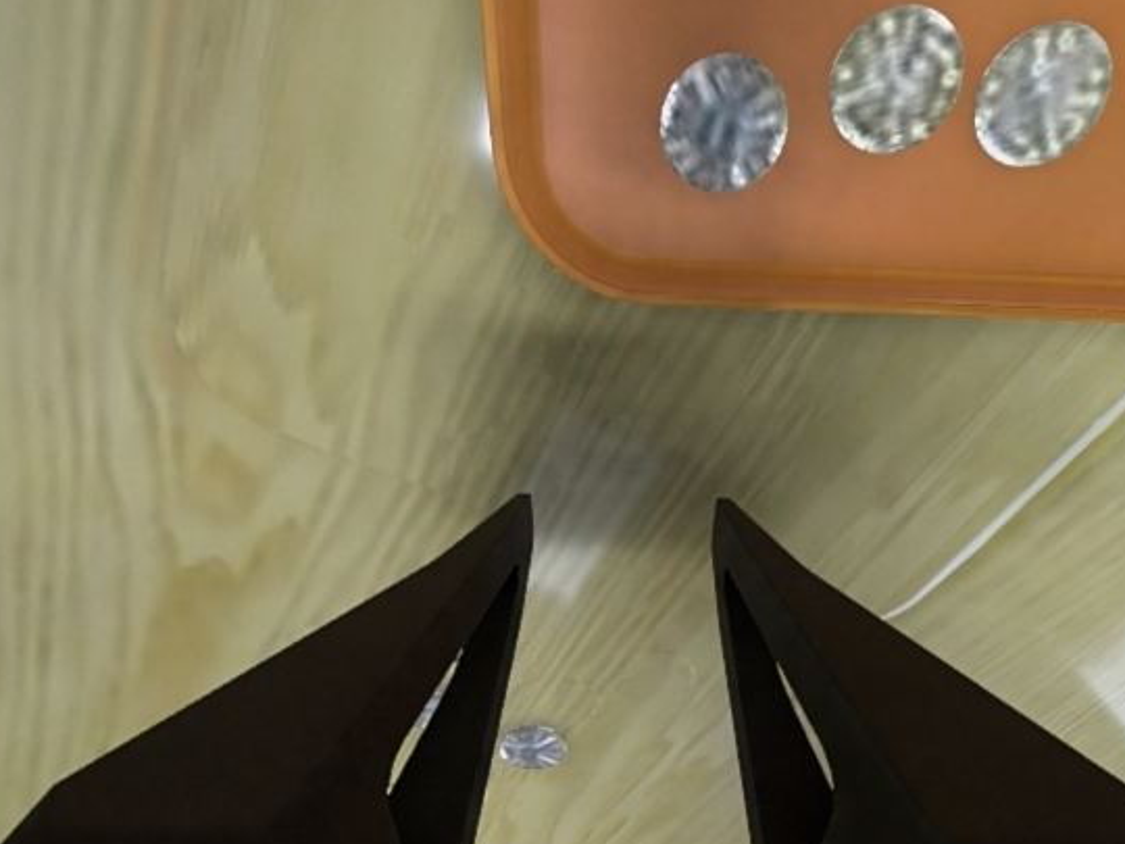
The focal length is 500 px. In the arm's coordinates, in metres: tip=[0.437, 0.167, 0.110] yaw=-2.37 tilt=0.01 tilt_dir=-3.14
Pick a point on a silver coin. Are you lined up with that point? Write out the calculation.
Silver coin: at (526, 751)
Where the gripper would land: (625, 449)
Offset right in the image ≈ -0.035 m
Offset up in the image ≈ -0.136 m
Image right, in the arm's axes = (cos(yaw), sin(yaw)) = (cos(-2.37), sin(-2.37)) = (-0.717, -0.697)
Image up, in the arm's axes = (-sin(yaw), cos(yaw)) = (0.697, -0.717)
Move = offset right * image right + offset up * image up = -0.035 * (-0.717, -0.697) + (-0.136) * (0.697, -0.717) = (-0.070, 0.122) m
Goal = tip + move = (0.437, 0.167) + (-0.070, 0.122) = (0.367, 0.289) m
Distance to move = sqrt((-0.070)^2 + 0.122^2) = 0.141 m
Lined up (within 0.02 m)? 0.141 >= 0.02, so no
